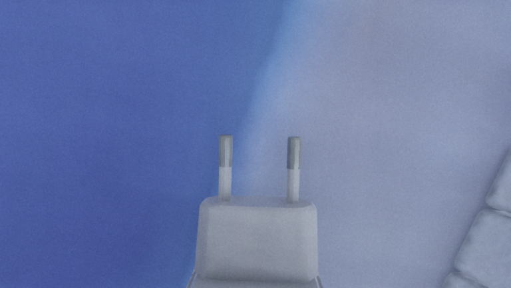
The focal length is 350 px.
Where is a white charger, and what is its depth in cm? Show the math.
Location: (227, 241)
Edge pixels: (199, 211), (316, 211)
Size in the image = 316 − 199 = 117 px
Actual size ≈ 3.2 cm
Distance = focal length × actual size / size in the image = 350 × 3.2 / 117 = 9.6 cm
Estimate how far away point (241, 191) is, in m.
0.145
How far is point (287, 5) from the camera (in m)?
0.136
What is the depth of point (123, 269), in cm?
13.4
